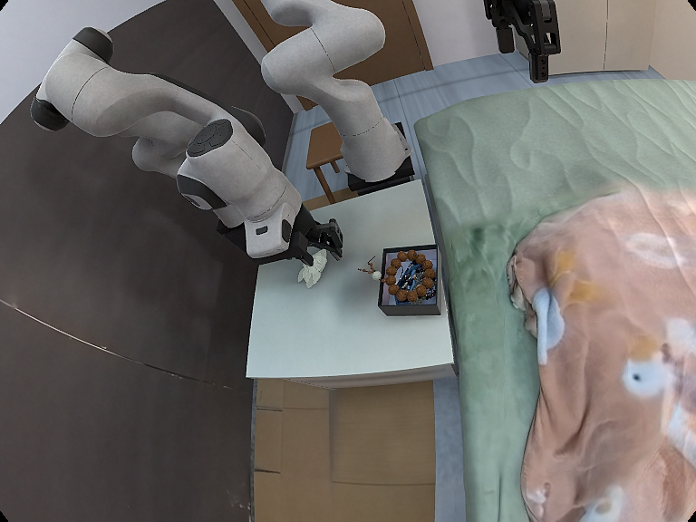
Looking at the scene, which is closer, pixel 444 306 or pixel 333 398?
pixel 444 306

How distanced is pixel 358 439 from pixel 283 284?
581 millimetres

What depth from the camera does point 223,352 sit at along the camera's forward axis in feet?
3.27

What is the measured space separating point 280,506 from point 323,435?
35.2cm

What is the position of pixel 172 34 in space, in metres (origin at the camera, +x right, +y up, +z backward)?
(-0.807, 1.041, -0.904)

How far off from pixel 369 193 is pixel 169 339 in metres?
0.75

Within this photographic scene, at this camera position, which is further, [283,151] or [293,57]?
[283,151]

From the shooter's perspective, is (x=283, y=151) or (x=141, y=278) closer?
(x=141, y=278)

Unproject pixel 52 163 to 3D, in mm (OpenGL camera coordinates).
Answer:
(-788, 260, -470)

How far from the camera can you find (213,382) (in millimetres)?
908

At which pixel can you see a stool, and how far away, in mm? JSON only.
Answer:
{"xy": [322, 150], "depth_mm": 1131}

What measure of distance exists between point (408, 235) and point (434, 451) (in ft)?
2.16

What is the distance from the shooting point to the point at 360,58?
0.47 metres

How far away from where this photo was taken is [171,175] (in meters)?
0.67

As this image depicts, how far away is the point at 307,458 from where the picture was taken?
0.87 metres

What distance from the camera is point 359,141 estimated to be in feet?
2.03

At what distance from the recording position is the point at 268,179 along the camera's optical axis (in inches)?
14.93

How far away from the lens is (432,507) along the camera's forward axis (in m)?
0.65

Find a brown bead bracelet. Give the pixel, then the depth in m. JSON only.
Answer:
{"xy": [411, 253], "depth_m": 0.522}
